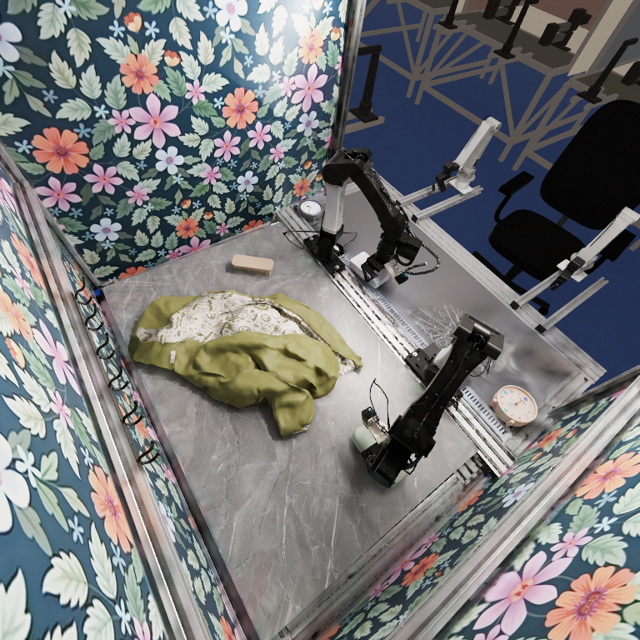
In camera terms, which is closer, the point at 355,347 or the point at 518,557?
the point at 518,557

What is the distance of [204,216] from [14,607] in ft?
4.039

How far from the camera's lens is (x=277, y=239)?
54.36 inches

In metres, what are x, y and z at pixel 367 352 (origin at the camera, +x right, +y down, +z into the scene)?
(0.158, 0.109, 1.135)

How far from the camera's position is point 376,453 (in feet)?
2.719

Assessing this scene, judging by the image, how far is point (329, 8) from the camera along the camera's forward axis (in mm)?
990

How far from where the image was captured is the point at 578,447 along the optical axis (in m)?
0.616

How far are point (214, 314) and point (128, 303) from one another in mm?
292

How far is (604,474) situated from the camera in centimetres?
56.6

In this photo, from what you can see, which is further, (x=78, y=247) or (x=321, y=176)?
(x=321, y=176)

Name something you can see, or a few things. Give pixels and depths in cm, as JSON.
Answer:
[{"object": "beige round clock", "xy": [513, 408], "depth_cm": 103.6}, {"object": "brush", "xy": [239, 263], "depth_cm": 124.0}, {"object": "green jacket", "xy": [296, 365], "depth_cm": 100.4}, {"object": "round gray clock", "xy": [307, 205], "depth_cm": 145.2}]

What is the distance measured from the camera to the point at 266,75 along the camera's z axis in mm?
1029

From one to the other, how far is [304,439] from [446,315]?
68.1cm

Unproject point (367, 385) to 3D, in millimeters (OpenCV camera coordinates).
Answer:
(147, 204, 1071)

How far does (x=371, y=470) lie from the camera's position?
71.9cm

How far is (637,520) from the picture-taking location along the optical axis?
40.6 centimetres

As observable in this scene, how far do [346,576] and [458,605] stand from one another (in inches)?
16.52

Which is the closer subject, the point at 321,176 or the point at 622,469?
the point at 622,469
